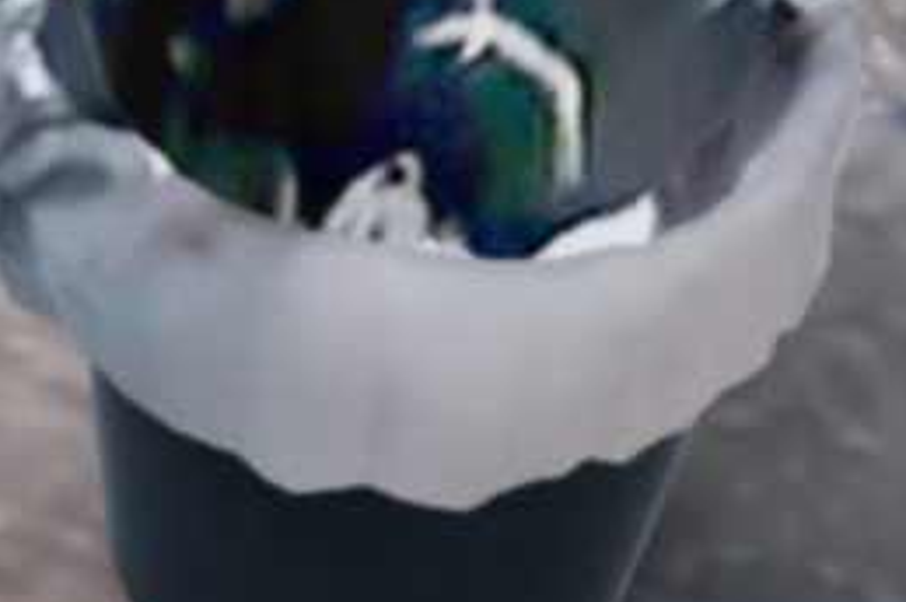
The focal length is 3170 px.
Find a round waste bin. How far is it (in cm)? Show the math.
Pixel: (271, 376)
Edge pixels: (70, 338), (852, 17)
Span in pixels = √((852 − 70)² + (338 − 17)²) = 845 px
Real span ≈ 24.3 cm
Distance from the camera = focal length × real span / span in pixels = 3170 × 24.3 / 845 = 91.2 cm
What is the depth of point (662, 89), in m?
1.024
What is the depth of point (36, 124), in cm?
85.8
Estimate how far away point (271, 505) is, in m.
0.926
